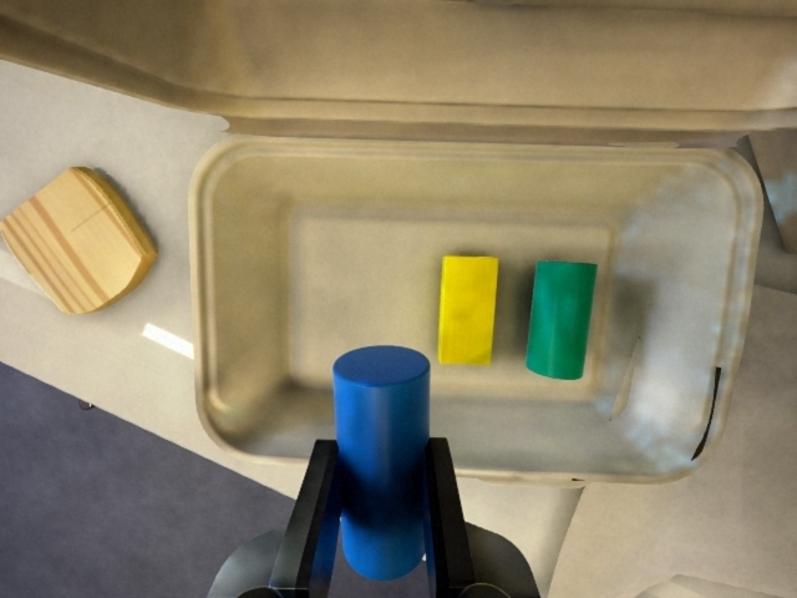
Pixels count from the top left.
Needed: the hand-frame displacement taking the fingertips to the green toy block at (x=568, y=323).
right by 8.5 centimeters / up by 1.8 centimeters / forward by 6.4 centimeters
The light wooden block at (x=92, y=263): how far above or below the gripper axis, as the wrist camera sees it?
up by 3.9 centimeters
Operator question: how far should I jog the arm left/right and up/down to center on the yellow slab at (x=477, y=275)?
right by 4.5 centimeters / up by 3.6 centimeters
Should the end effector go left or right so it's aligned with the light wooden block at (x=92, y=263)?
left
fingertips to the yellow slab, forward component along the gripper's axis only?
8.4 centimeters
